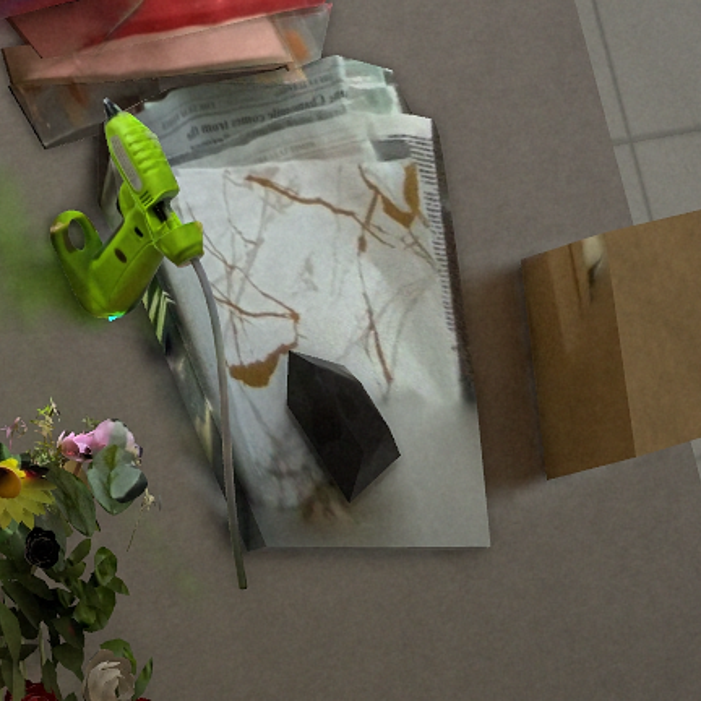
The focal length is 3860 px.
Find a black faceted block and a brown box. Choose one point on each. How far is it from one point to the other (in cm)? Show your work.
Black faceted block: at (330, 419), depth: about 335.4 cm
Brown box: at (591, 349), depth: about 355.0 cm
Gap in the image plane: about 24.7 cm
Depth gap = 355.0 - 335.4 = 19.6 cm
Distance = sqrt(gap in the image plane^2 + depth gap^2) = sqrt(24.7^2 + 19.6^2) = 31.5 cm
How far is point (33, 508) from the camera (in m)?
2.951
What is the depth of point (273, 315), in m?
3.381
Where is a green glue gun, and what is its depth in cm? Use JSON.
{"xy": [116, 270], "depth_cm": 323.1}
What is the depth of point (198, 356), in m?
3.296
